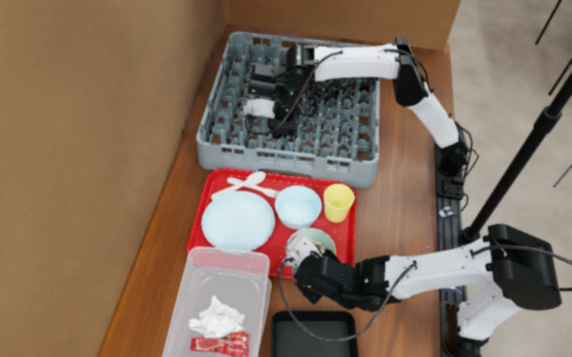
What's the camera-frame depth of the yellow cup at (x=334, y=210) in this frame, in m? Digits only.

1.16

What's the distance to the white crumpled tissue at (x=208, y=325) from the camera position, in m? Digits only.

1.00

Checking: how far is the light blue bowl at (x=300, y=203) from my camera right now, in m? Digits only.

1.25

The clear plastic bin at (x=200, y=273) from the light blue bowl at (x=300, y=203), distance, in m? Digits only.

0.32

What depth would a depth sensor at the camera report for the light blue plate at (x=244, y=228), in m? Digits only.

1.20

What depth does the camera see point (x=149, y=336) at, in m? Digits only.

1.04

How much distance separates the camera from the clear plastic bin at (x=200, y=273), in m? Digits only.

1.12

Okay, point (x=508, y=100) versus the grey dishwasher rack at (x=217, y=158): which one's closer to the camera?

grey dishwasher rack at (x=217, y=158)

